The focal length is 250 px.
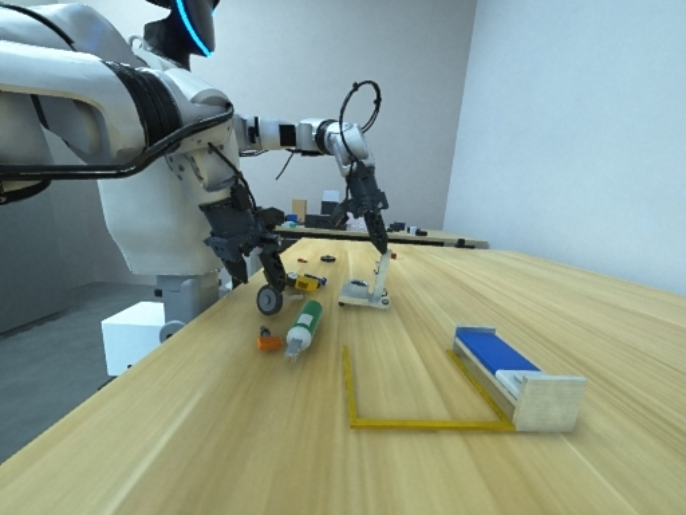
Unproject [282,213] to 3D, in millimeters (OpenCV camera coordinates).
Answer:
(-87, -62, 356)

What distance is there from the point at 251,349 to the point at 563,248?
1.33m

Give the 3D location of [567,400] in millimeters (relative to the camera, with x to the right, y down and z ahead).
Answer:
(185, 118, 206)

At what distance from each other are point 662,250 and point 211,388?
1210mm

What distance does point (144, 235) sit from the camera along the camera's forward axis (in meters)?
0.34

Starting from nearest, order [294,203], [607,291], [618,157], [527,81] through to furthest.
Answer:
[607,291] → [618,157] → [527,81] → [294,203]

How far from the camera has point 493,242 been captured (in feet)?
5.21

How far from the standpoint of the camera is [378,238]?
42.2cm

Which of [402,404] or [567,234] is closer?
[402,404]

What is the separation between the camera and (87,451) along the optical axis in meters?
0.17

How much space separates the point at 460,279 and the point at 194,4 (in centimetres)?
75.1

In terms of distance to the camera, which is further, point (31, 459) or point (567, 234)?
point (567, 234)

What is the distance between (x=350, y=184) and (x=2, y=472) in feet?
1.40

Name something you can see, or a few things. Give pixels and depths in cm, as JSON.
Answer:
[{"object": "cylinder", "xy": [308, 313], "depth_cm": 33.7}, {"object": "wheel axle", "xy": [272, 303], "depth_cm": 37.7}, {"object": "bed", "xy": [551, 411], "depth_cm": 20.8}]

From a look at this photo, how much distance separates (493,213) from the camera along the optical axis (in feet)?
5.28

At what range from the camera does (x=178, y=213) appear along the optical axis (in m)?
0.33

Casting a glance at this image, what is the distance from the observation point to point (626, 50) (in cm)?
89.2

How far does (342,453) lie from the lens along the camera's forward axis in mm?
181
